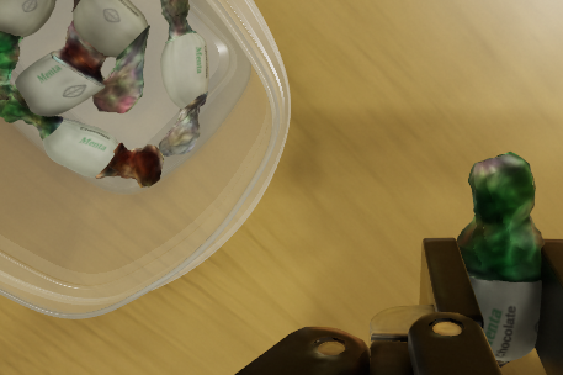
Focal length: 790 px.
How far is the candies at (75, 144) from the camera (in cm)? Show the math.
True span ≈ 1.7 cm
Edge pixels: (67, 167), (83, 123)
Span in pixels = √((83 - 67)² + (167 - 123)²) = 47 px
Distance from the camera = focal length · true span / span in pixels = 790 · 1.7 / 47 = 28.6 cm
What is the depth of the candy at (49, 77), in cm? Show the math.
True span ≈ 2.0 cm
Edge pixels: (37, 60), (72, 108)
Span in pixels = √((72 - 37)² + (108 - 60)²) = 59 px
Distance from the camera = focal length · true span / span in pixels = 790 · 2.0 / 59 = 26.8 cm
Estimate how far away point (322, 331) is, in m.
0.121
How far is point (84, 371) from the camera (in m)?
0.333
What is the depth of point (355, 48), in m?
0.287
